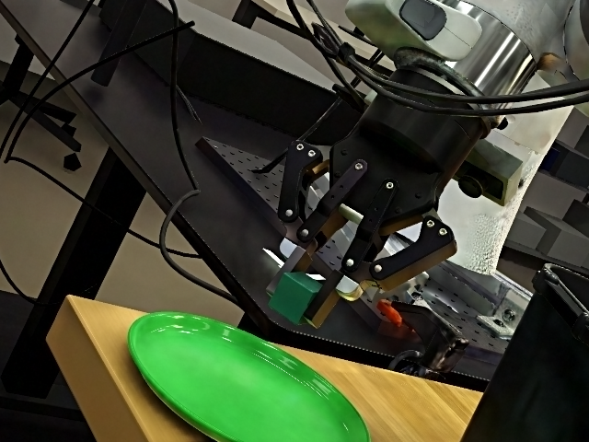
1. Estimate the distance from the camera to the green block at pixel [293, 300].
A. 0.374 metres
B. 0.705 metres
B.
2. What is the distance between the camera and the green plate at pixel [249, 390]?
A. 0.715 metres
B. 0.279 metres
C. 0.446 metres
A.
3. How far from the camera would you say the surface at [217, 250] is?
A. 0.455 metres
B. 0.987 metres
B.
